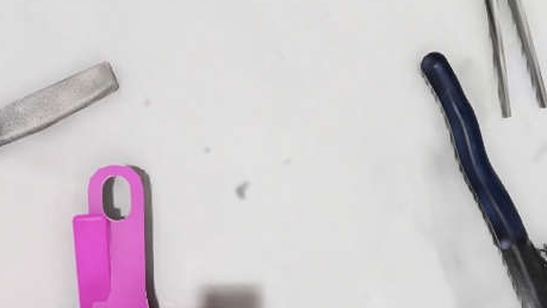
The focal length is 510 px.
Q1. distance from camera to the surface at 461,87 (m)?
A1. 0.257 m

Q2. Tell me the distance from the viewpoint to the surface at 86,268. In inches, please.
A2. 7.4 in

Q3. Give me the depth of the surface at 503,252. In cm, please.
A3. 25.9 cm

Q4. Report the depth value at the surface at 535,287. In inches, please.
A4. 10.0 in

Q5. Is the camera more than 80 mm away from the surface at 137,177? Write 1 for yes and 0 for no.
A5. 1

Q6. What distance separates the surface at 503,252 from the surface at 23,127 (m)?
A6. 0.228 m

